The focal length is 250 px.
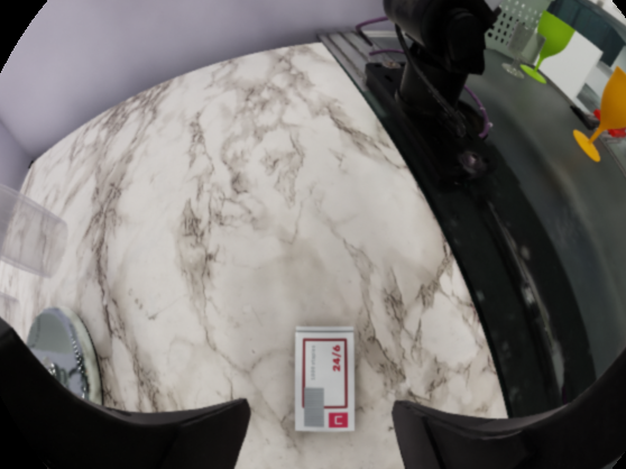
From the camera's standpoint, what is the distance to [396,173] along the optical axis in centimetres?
21.7

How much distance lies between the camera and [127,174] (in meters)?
0.242

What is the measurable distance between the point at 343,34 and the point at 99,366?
0.606 metres

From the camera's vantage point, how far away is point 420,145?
0.701 ft

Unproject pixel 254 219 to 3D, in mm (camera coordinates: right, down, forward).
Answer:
(-48, -12, 203)

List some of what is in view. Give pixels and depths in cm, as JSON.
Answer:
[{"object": "clear wine glass", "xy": [45, 257], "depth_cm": 11.7}, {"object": "green goblet", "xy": [546, 53], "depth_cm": 27.1}, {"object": "yellow-orange goblet", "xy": [585, 143], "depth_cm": 23.6}]

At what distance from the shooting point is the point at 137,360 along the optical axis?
6.08 inches

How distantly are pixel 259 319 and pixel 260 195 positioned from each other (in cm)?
10.3

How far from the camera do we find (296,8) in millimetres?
326

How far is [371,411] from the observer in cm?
13.6

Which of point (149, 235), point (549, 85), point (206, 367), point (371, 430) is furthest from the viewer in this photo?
point (549, 85)

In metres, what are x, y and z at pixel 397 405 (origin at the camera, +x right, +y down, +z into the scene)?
(0.037, 0.079, 0.093)

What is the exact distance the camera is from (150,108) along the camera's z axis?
30.2cm

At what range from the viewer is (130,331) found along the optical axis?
16.5 cm

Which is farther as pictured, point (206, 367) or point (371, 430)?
point (206, 367)

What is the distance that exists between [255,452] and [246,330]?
9.2cm

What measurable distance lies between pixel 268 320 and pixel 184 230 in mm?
109
